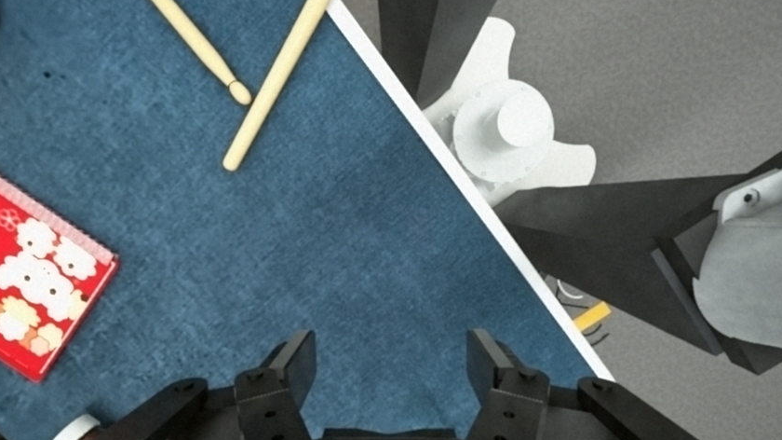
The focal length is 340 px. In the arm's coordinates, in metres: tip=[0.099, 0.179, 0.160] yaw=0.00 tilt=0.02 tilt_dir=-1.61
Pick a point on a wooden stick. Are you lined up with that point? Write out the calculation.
Wooden stick: at (266, 101)
Spot straight below the gripper: (391, 261)
Error right in the image ≈ -0.118 m
Error up in the image ≈ 0.159 m
Image right, in the arm's axes = (cos(yaw), sin(yaw)) = (cos(0.00), sin(0.00)) = (1.000, 0.000)
Image up, in the arm's axes = (-sin(yaw), cos(yaw)) = (0.000, 1.000)
Move = error right · image right + error up · image up = -0.118 · (1.000, 0.000) + 0.159 · (0.000, 1.000) = (-0.118, 0.159) m
Target = tip + move = (0.099, 0.179) + (-0.118, 0.159) = (-0.019, 0.338) m
Length of the move = √((-0.118)² + 0.159²) = 0.198 m
Lined up (within 0.02 m)? 0.198 ≥ 0.02, so no
